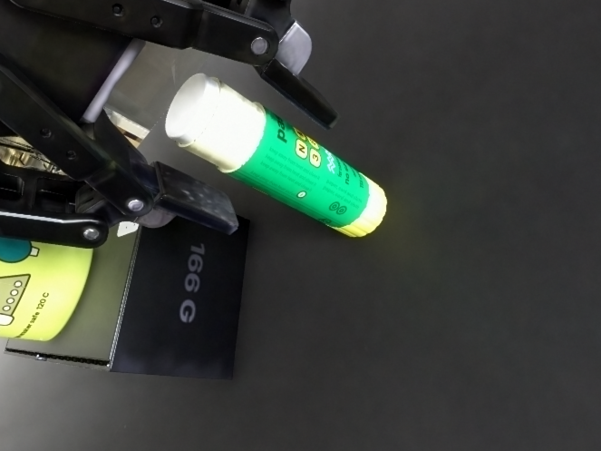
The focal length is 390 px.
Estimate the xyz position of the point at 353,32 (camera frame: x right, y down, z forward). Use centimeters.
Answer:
(3.3, -12.5, 25.3)

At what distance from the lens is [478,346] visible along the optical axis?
0.15 m

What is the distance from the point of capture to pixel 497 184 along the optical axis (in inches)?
6.55

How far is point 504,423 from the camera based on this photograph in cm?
14.2

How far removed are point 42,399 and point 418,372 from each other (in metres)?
0.42

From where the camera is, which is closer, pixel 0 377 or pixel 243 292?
pixel 243 292

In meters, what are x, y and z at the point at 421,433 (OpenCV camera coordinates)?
(0.044, 0.078, 0.157)

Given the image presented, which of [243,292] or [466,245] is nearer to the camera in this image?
[466,245]

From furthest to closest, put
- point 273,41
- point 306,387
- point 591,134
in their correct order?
point 306,387 → point 591,134 → point 273,41

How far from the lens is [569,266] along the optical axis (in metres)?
0.14

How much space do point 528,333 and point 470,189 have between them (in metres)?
0.06

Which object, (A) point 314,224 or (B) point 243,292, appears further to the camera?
(B) point 243,292

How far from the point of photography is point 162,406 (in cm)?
26.3

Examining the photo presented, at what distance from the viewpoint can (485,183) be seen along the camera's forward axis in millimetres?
169

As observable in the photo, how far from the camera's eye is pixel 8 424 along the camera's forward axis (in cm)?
44.6

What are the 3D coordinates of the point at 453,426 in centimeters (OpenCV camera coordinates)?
(5.4, 7.2, 15.1)

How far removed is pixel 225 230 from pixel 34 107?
83 millimetres

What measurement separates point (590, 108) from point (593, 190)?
32 millimetres

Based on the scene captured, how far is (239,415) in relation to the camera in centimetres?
21.7

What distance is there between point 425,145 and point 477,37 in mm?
57

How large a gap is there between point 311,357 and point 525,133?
0.14 meters

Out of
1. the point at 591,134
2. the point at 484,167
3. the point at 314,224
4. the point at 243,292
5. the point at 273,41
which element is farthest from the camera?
the point at 243,292

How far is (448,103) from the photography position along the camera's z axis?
0.19 m
